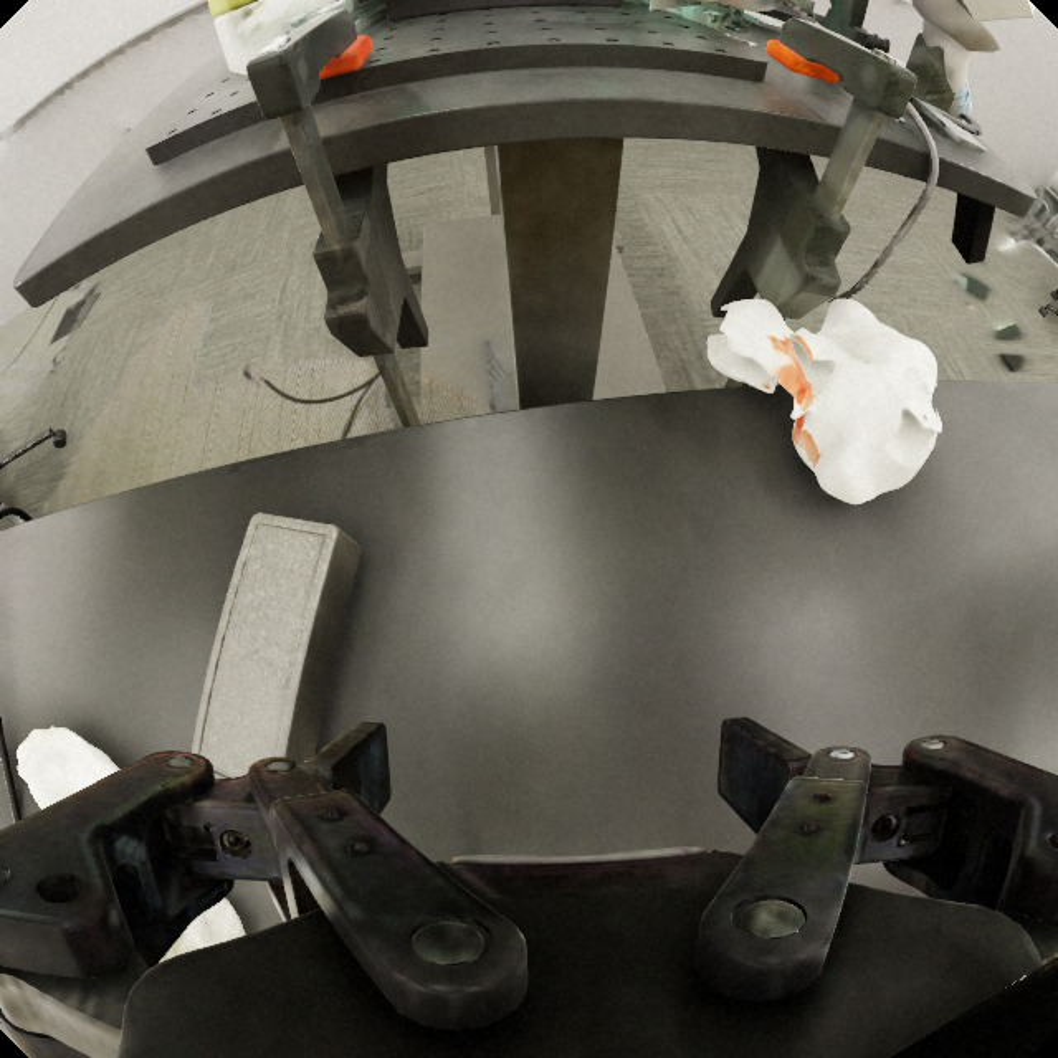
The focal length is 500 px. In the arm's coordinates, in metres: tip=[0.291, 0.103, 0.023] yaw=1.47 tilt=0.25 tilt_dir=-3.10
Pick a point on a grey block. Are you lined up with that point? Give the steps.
Grey block: at (285, 714)
Spot straight below the gripper: (552, 737)
Offset right in the image ≈ -0.108 m
Offset up in the image ≈ 0.003 m
Image right, in the arm's axes = (cos(yaw), sin(yaw)) = (cos(1.47), sin(1.47)) = (0.101, 0.995)
Image up, in the arm's axes = (-sin(yaw), cos(yaw)) = (-0.995, 0.101)
Move = offset right × image right + offset up × image up = -0.108 × (0.101, 0.995) + 0.003 × (-0.995, 0.101) = (-0.014, -0.107) m
Target = tip + move = (0.291, 0.103) + (-0.014, -0.107) = (0.277, -0.004) m
Distance to move = √((-0.014)² + (-0.107)²) = 0.108 m
Lined up (within 0.02 m)? 0.108 ≥ 0.02, so no
